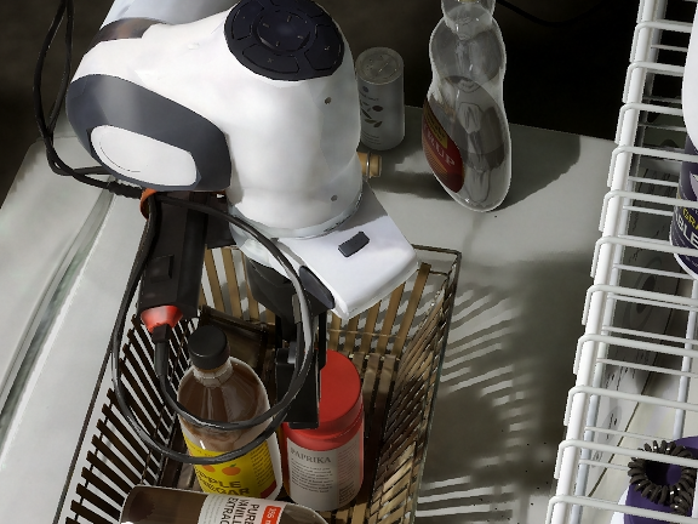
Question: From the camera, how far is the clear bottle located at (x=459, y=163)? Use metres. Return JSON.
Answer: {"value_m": 1.68}

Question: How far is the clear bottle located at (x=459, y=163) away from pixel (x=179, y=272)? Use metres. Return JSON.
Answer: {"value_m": 0.46}

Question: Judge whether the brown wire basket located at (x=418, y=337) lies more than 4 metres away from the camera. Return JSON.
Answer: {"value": false}

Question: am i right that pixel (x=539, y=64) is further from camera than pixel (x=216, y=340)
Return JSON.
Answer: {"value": true}

